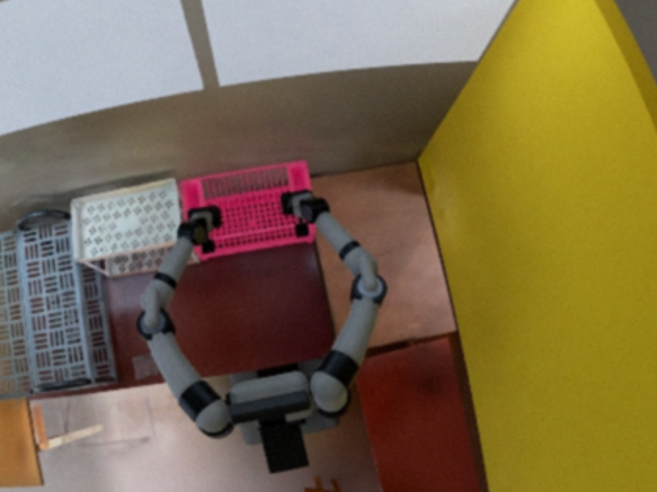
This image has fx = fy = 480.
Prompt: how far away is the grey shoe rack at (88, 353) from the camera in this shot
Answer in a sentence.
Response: Seen from the camera, the grey shoe rack at (88, 353) lies at a depth of 4.6 feet.

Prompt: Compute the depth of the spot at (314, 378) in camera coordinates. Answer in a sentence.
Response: Relative to the camera, the spot at (314, 378) sits at a depth of 3.5 feet.

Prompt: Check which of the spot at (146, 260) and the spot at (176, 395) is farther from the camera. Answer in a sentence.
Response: Of the spot at (146, 260) and the spot at (176, 395), the one sitting further away is the spot at (146, 260).

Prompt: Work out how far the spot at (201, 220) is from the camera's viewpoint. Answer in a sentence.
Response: Looking through the camera, the spot at (201, 220) is about 4.3 feet away.

